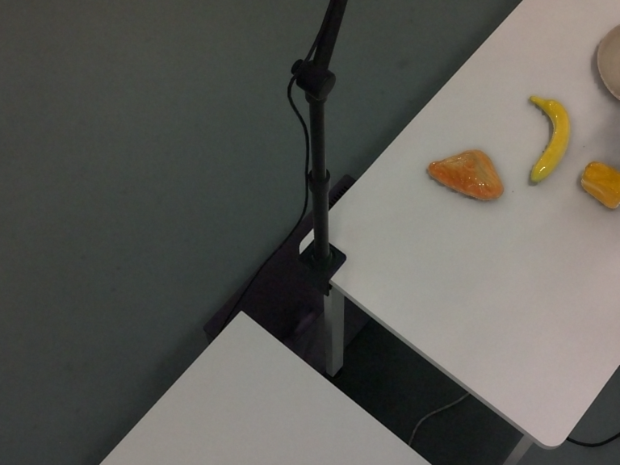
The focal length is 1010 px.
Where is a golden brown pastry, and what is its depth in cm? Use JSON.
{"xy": [476, 169], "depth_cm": 194.7}
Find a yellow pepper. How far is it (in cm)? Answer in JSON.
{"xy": [606, 181], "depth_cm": 190.5}
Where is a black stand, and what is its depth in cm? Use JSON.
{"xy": [336, 258], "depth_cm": 190.2}
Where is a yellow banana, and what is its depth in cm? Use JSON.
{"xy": [547, 165], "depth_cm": 194.7}
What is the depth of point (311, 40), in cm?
308.1
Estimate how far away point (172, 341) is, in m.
2.69
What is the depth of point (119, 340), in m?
2.69
